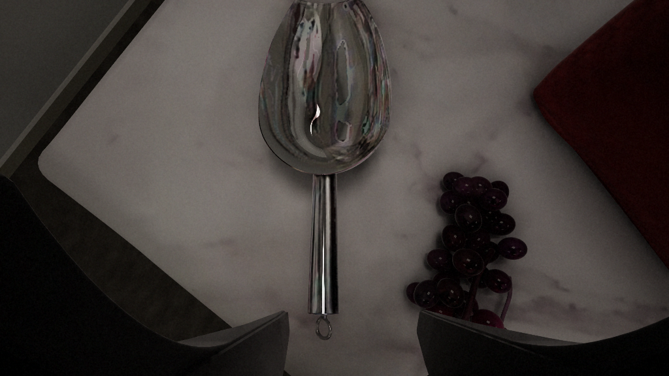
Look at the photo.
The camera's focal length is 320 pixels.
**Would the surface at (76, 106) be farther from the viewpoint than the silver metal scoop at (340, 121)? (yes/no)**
Yes.

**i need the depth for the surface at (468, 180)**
25.8 centimetres.

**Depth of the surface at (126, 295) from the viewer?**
100.0 centimetres.

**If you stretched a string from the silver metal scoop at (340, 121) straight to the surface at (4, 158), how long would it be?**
128.4 centimetres.

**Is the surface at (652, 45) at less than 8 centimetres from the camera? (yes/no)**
No.

